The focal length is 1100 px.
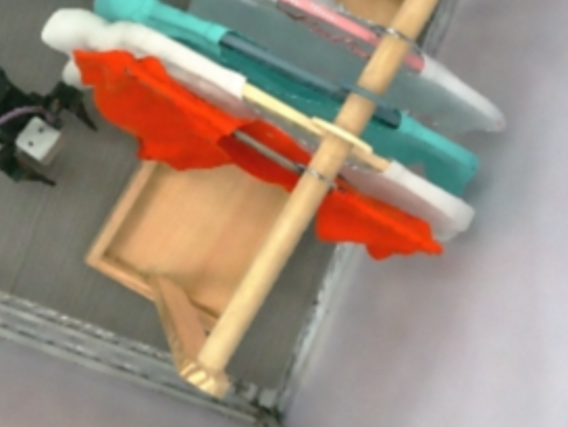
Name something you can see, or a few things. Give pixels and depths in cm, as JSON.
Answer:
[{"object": "wooden clothes rack", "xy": [171, 230], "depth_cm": 155.7}, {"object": "pale yellow hanger", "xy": [317, 130], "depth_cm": 108.7}, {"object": "pink hanger", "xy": [331, 17], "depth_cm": 107.1}, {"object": "blue-grey hanger", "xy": [340, 92], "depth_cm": 107.4}]

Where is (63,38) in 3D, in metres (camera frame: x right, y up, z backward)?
(-0.248, 0.197, -1.234)

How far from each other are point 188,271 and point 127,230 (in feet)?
0.344

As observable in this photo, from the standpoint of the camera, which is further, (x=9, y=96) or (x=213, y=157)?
(x=213, y=157)

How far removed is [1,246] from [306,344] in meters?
0.469

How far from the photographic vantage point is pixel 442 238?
1.272 meters

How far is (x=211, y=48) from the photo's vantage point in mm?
1096

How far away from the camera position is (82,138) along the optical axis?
1.521m

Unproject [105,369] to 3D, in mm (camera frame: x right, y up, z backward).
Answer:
(-261, -228, -1610)

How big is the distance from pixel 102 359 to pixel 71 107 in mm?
432

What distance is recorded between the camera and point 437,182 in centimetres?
133.1

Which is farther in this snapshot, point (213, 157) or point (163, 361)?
point (163, 361)

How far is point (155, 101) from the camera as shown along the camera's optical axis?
1.304m

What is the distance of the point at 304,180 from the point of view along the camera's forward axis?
1008 mm

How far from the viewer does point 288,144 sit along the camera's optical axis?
1110 millimetres

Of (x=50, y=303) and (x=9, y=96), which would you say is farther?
(x=50, y=303)

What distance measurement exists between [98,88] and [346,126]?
1.342ft

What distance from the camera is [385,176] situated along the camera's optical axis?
1.110m
